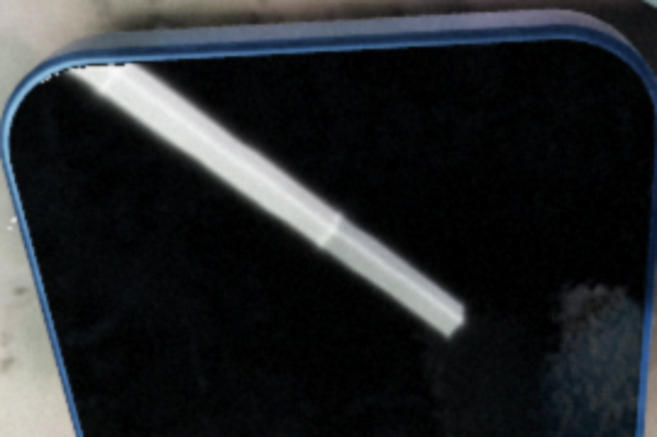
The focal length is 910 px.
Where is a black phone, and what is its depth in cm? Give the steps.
Pixel: (467, 355)
Edges: (42, 312), (652, 312)
Apparent size = 652 - 42 = 610 px
Physical size ≈ 7.1 cm
Depth = focal length · physical size / apparent size = 910 · 7.1 / 610 = 10.6 cm
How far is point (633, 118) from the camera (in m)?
0.096
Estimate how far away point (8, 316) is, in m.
0.117
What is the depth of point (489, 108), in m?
0.095
